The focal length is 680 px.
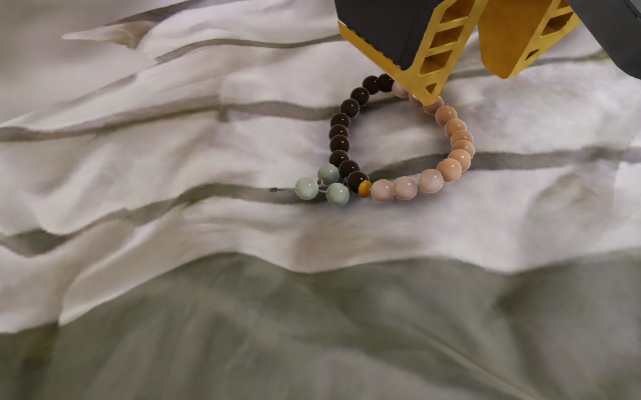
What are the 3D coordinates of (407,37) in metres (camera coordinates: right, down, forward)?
(0.025, -0.047, 0.197)

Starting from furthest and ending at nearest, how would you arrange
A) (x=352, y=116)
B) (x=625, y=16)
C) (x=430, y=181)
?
(x=352, y=116)
(x=430, y=181)
(x=625, y=16)

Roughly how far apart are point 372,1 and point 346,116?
0.235 feet

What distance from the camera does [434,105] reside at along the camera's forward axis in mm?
267

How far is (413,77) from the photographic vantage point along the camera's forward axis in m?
0.217

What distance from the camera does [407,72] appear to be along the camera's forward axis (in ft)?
0.698

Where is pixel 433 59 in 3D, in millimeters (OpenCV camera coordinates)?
(37, -46, 225)

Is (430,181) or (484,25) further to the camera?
(484,25)

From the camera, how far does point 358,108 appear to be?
279 mm

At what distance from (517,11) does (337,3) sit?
6.2 centimetres

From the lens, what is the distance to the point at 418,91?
22.7cm

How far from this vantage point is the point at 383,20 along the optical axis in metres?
0.205

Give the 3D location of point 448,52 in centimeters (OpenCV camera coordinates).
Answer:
(4.1, -4.7, 21.7)

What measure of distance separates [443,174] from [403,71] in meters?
0.039

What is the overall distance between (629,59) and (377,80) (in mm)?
149

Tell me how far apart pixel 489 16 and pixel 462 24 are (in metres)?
0.050

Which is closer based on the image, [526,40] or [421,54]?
[421,54]

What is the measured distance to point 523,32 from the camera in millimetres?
236

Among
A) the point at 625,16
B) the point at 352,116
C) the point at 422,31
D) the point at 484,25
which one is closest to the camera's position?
the point at 625,16

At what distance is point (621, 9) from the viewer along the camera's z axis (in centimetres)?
14.1

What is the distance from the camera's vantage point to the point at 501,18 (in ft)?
0.798

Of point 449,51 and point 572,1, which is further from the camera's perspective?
point 449,51

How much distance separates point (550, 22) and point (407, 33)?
0.075 metres
